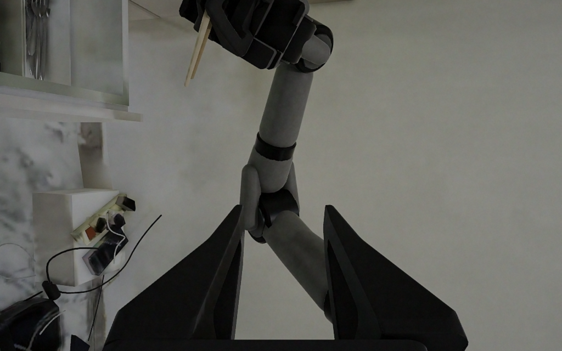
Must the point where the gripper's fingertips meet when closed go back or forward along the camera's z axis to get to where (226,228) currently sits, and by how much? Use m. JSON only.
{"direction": "back", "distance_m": 0.029}

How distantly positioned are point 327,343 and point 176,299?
37 mm

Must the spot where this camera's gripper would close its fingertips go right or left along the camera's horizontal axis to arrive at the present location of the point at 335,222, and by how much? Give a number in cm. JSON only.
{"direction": "right", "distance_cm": 1.9}

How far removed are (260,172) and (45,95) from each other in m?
0.352

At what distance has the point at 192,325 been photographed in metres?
0.081

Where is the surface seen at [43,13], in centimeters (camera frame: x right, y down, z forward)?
(-45.2, -30.9, 69.3)

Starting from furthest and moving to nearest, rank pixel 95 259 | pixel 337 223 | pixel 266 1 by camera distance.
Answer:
pixel 95 259 → pixel 266 1 → pixel 337 223

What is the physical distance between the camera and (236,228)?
0.433ft

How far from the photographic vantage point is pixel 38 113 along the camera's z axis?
0.570 meters

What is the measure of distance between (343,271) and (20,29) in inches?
29.44

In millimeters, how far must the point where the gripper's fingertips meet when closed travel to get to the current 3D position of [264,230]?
431

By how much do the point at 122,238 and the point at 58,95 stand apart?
2.565 ft

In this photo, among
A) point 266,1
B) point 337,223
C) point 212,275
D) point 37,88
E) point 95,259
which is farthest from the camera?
point 95,259

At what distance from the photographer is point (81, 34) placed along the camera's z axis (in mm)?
739

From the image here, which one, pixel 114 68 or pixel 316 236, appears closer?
pixel 316 236

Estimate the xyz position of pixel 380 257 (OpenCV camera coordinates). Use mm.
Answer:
(30, 24, 108)

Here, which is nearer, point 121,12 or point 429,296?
point 429,296

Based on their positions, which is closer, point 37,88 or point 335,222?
point 335,222

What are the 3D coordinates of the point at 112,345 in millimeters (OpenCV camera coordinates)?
(-36, 36, 77)

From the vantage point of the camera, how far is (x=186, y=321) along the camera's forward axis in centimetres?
8.1

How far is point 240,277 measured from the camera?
0.145m

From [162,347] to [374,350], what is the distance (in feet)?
0.147

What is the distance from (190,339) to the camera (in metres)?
0.078

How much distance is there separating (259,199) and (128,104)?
36.4 cm

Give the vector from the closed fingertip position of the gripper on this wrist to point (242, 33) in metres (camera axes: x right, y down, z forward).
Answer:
(-0.033, -0.136, 0.147)

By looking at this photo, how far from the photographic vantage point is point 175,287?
0.306 ft

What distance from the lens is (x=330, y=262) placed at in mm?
143
